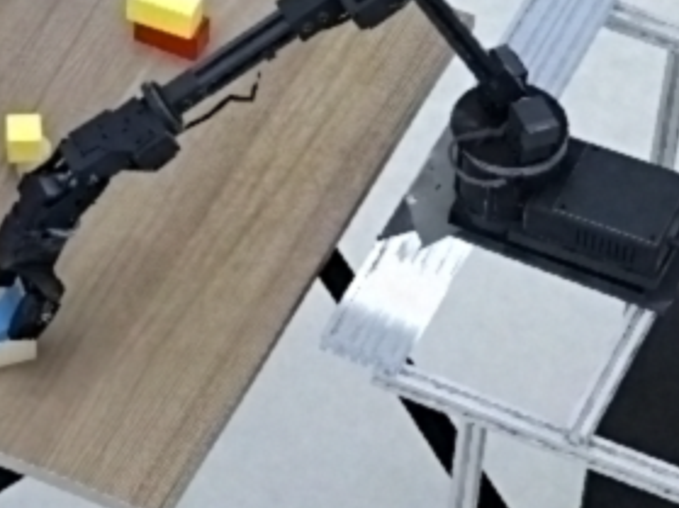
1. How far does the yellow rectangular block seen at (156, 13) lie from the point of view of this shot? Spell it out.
three hundred seventy-four centimetres
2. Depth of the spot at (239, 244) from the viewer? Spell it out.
three hundred sixty-four centimetres
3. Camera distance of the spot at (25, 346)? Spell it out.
three hundred fifty-two centimetres
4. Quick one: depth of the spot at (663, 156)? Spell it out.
three hundred ninety-seven centimetres
